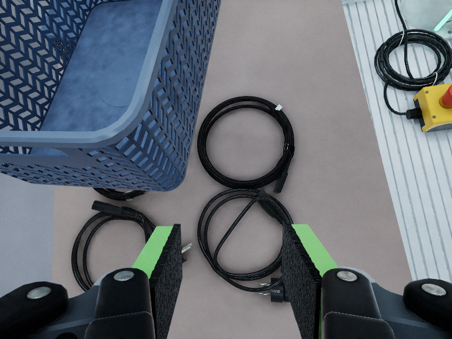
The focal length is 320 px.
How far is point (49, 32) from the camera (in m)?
0.382
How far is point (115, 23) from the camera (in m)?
0.427
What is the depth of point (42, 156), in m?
0.242
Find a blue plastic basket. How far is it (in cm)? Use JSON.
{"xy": [137, 122], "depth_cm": 18.8}
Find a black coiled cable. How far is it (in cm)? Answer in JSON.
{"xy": [275, 290], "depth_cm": 48.0}
